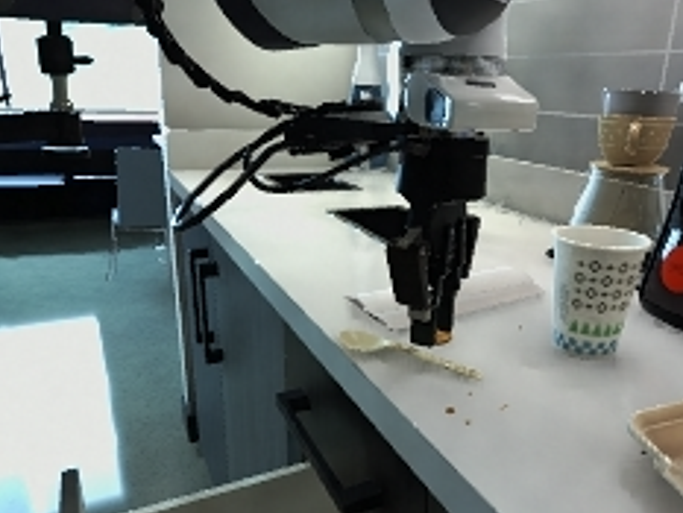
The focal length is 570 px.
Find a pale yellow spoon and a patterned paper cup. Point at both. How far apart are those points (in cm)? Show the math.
Pale yellow spoon: pixel (353, 341), depth ≈ 54.7 cm
Patterned paper cup: pixel (596, 274), depth ≈ 50.1 cm
Gap across the image ≈ 22.9 cm
Depth gap = 54.7 - 50.1 = 4.6 cm
Total distance = √(gap across the image² + depth gap²) = √(22.9² + 4.6²) = 23.4 cm
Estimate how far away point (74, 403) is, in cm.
198.8
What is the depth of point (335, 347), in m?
0.549
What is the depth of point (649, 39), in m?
0.887
